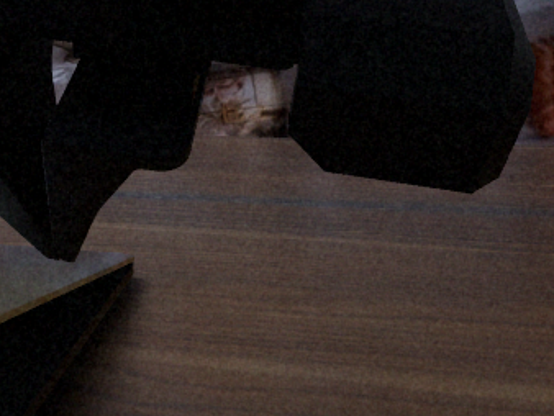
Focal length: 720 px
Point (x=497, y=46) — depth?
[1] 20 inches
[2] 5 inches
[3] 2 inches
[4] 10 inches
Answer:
2
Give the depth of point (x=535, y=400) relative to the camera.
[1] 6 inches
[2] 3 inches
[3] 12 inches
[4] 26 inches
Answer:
3
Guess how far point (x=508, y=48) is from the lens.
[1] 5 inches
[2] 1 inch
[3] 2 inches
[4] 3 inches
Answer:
1
